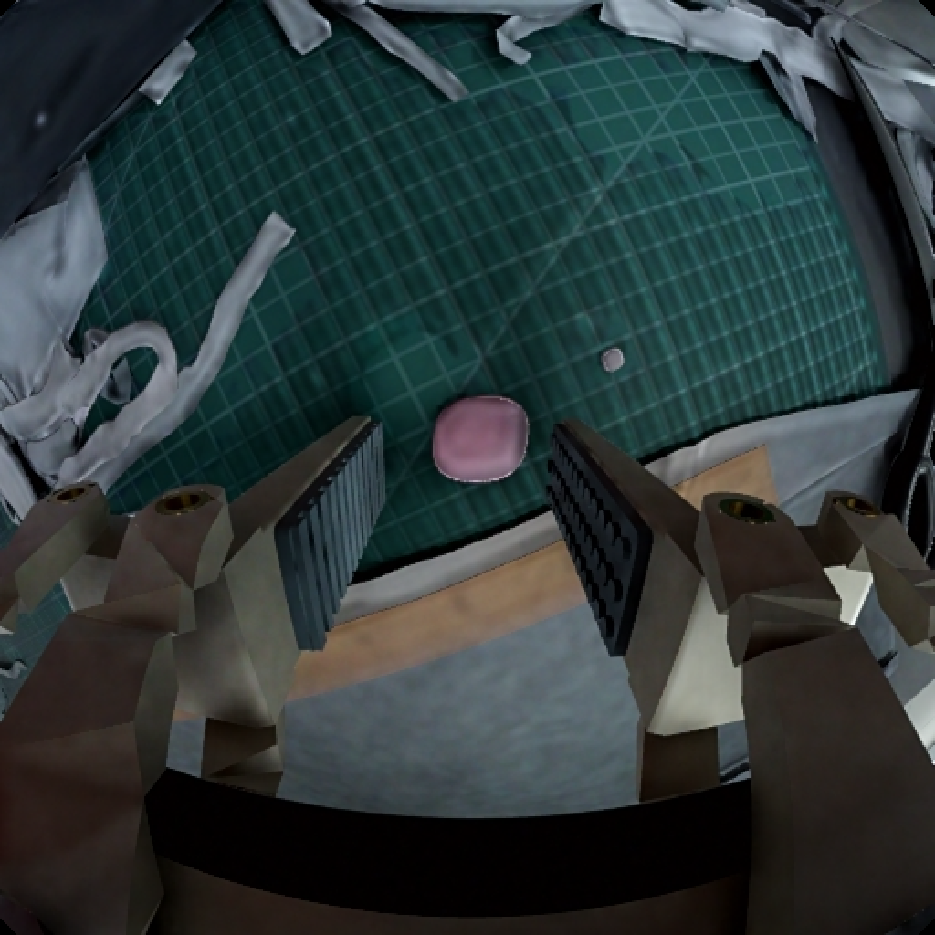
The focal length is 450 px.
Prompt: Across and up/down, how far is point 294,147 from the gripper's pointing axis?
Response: 4.8 cm to the left / 8.6 cm up

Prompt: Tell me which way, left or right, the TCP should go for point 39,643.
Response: Left

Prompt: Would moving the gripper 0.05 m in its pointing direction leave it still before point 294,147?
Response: No

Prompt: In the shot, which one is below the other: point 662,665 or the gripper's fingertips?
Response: Point 662,665

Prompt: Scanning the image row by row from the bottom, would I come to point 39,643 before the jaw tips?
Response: Yes

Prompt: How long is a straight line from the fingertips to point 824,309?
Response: Approximately 12.6 cm

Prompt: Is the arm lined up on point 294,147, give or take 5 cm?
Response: No

